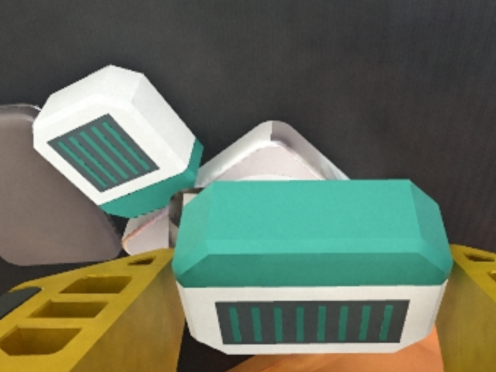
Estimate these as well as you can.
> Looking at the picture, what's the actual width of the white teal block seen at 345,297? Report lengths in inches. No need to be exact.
2 in
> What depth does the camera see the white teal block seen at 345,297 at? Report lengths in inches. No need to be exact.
5 in
